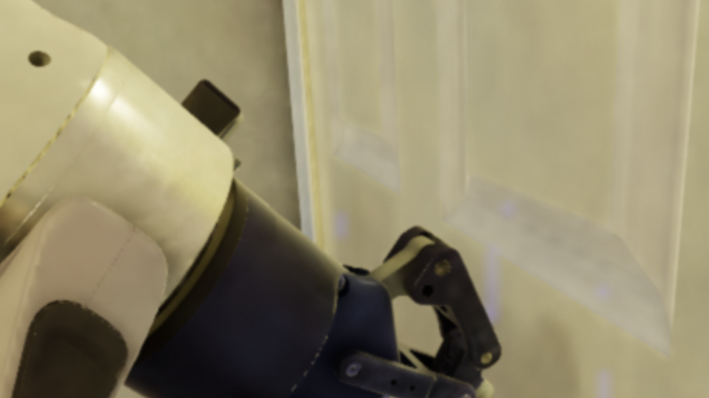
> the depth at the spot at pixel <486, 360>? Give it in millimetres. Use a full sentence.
Measured from the camera, the spot at pixel <486, 360> is 266 mm away.
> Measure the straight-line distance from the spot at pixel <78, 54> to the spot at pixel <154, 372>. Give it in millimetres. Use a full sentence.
A straight line from the spot at pixel <78, 54> to the spot at pixel <154, 372> would be 89 mm long.
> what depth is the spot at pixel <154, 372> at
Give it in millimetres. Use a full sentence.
The photo places the spot at pixel <154, 372> at a depth of 192 mm.
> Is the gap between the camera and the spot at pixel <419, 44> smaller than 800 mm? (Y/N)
Y
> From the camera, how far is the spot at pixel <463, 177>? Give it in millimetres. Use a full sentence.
The distance from the camera to the spot at pixel <463, 177> is 524 mm.
